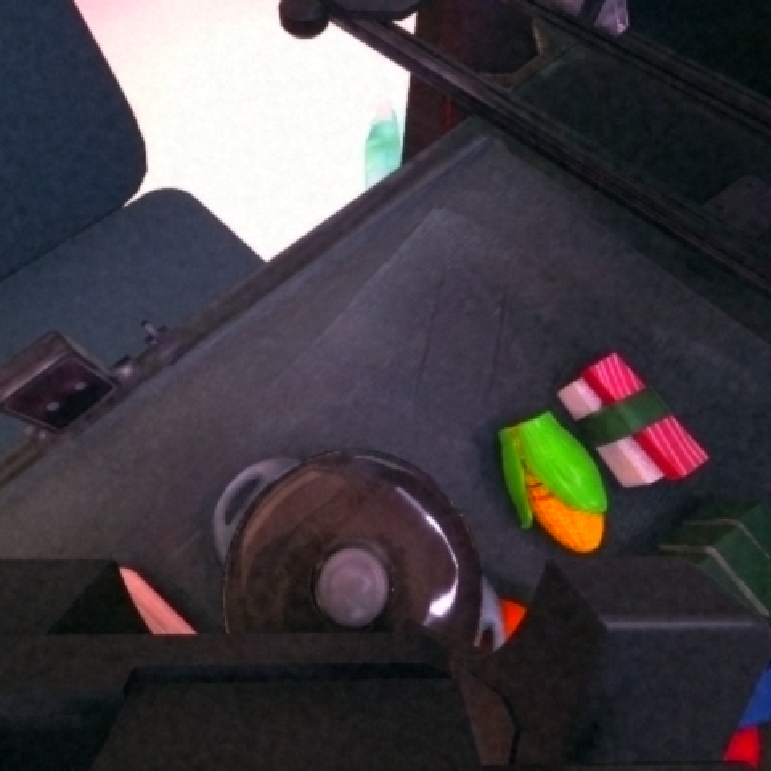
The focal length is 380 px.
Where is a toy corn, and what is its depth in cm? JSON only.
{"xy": [558, 448], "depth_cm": 20.5}
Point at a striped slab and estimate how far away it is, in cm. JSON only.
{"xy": [677, 465], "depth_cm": 21.2}
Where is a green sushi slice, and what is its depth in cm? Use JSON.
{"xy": [728, 545], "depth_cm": 19.4}
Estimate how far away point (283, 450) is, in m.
0.246
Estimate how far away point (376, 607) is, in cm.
14.1
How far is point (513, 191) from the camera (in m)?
0.329
